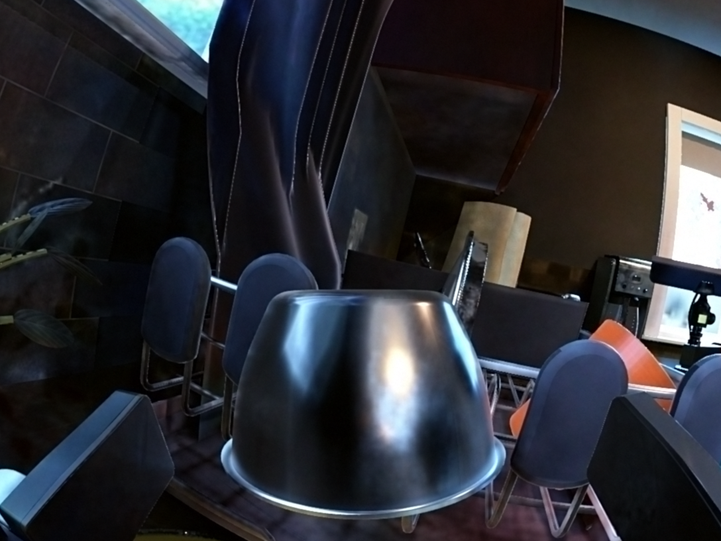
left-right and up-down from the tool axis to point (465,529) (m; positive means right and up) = 0.046, -0.153
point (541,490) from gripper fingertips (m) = 0.155
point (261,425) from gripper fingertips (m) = 0.034
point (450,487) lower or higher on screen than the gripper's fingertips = lower
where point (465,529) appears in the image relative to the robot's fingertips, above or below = below
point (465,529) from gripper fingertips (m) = 0.176
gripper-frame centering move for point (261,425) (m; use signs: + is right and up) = -0.030, -0.013
